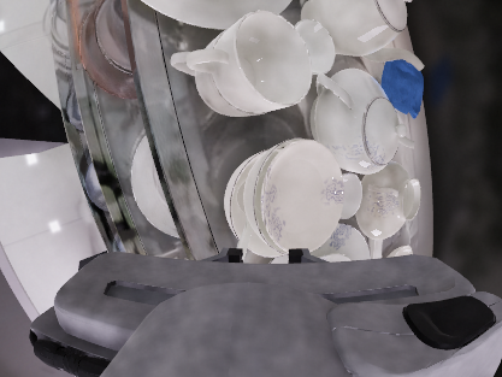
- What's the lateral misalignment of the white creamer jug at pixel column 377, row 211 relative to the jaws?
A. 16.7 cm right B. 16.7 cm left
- A.
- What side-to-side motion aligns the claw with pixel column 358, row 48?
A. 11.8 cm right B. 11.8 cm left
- A.
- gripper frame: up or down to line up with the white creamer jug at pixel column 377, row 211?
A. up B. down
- B.
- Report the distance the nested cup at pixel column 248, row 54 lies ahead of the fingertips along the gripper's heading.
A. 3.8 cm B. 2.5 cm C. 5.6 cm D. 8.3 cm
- D.
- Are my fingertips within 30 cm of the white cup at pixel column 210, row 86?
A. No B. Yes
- B.
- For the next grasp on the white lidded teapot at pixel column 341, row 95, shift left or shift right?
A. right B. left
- A.
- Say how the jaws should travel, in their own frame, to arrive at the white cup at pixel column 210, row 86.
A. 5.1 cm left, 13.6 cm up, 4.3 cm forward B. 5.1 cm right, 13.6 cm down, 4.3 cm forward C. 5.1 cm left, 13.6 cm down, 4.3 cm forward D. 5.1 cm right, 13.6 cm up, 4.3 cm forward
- A.
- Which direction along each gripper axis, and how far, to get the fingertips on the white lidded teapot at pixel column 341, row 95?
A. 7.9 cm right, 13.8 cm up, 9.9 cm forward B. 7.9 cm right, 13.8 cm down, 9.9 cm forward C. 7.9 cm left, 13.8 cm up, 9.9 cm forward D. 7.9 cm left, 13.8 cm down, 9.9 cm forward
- A.
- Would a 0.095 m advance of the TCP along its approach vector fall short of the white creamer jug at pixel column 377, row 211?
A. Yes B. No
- A.
